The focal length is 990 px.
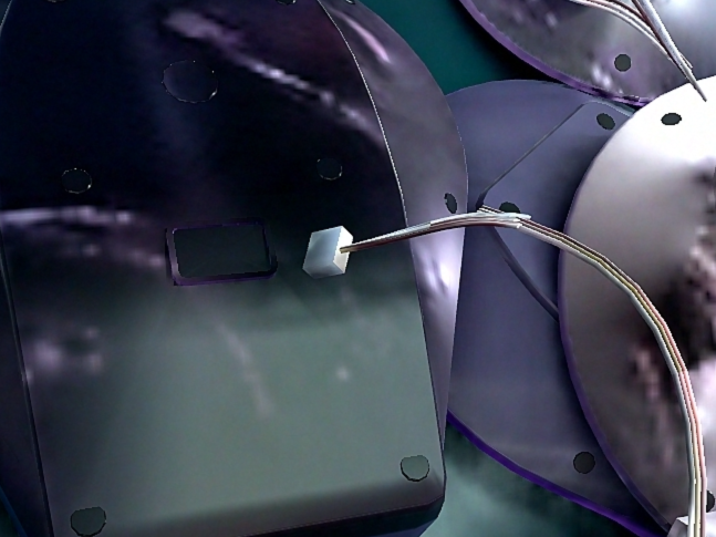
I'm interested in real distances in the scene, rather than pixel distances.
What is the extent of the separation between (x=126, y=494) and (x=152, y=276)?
0.113 feet

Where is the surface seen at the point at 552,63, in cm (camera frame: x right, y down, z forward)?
(4.9, -5.1, 24.4)

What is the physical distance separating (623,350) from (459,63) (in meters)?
0.10

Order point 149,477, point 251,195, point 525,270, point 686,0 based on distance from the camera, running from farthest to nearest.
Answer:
point 686,0, point 525,270, point 251,195, point 149,477

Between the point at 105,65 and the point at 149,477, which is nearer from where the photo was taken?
the point at 149,477

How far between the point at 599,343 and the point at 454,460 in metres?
0.04

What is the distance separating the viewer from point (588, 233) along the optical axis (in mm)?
193

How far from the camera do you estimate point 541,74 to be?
10.09 inches

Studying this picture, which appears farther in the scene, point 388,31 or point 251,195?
point 388,31

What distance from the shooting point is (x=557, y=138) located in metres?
0.22

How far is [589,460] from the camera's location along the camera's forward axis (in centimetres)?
18.6

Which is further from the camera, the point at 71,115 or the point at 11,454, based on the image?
the point at 71,115

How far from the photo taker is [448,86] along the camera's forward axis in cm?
24.1

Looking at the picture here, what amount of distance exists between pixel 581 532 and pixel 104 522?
0.335 feet

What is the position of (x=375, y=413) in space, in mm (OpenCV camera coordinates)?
(3, 23, 157)

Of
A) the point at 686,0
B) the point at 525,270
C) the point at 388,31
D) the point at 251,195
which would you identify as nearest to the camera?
the point at 251,195

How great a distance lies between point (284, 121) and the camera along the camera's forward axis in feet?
0.59

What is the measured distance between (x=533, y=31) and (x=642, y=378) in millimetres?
104

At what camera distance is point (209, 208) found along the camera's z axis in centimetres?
16.6

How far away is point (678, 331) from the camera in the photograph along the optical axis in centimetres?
17.9

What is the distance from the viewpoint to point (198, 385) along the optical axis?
15.2cm

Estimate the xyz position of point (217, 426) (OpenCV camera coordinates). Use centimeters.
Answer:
(-2.1, 2.4, 15.0)

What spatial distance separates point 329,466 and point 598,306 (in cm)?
6.5
